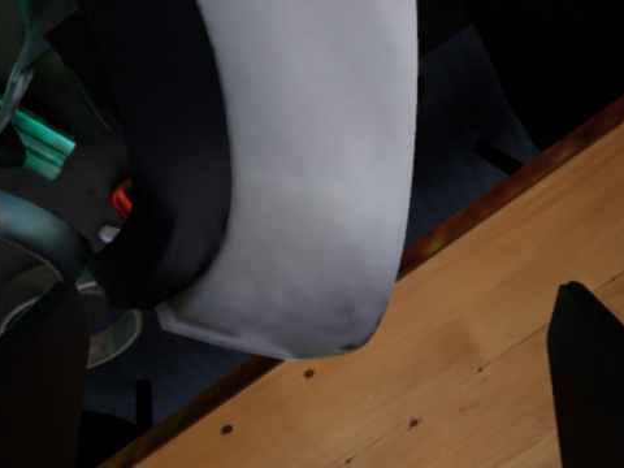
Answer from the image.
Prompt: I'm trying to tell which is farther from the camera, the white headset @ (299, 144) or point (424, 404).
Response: The farther one is point (424, 404).

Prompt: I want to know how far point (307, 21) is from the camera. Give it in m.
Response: Point (307, 21) sits about 0.117 m away.

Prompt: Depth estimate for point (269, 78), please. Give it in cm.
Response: Approximately 12.6 cm.

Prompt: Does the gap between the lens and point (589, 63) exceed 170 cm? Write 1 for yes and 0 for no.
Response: 0

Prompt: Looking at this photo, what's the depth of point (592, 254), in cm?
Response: I'd estimate 47.3 cm.

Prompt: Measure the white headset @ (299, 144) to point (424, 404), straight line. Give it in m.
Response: Just about 0.427 m.

